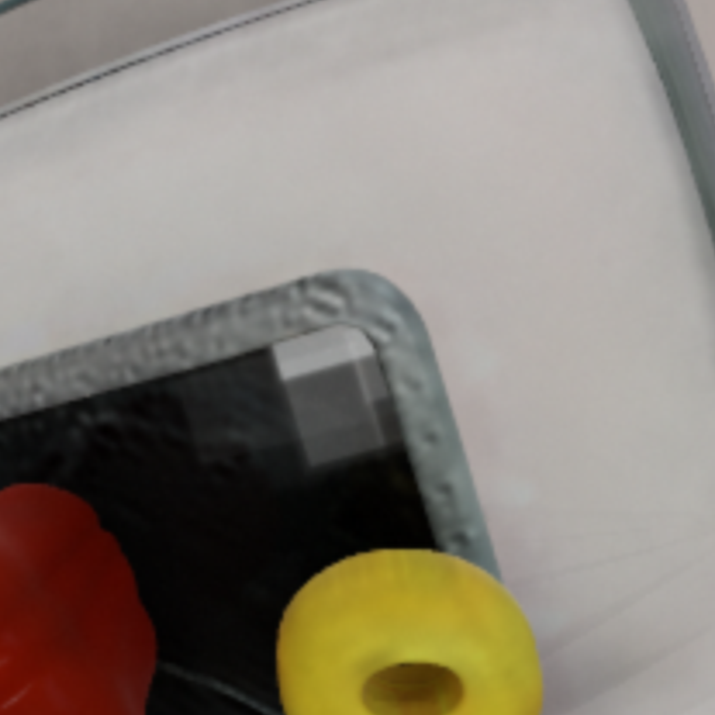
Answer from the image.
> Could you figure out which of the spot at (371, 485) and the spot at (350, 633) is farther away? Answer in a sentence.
Ranking the spot at (371, 485) and the spot at (350, 633) by depth, the farther comes out as the spot at (371, 485).
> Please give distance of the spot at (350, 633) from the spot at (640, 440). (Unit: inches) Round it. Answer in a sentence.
The straight-line distance between the spot at (350, 633) and the spot at (640, 440) is 3 inches.
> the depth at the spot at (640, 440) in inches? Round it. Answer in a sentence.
The spot at (640, 440) appears at a camera distance of 5 inches.
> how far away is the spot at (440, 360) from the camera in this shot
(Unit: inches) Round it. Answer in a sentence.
Measured from the camera, the spot at (440, 360) is 5 inches away.
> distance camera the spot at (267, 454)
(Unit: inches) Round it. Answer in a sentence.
The spot at (267, 454) lies at roughly 5 inches from the camera.
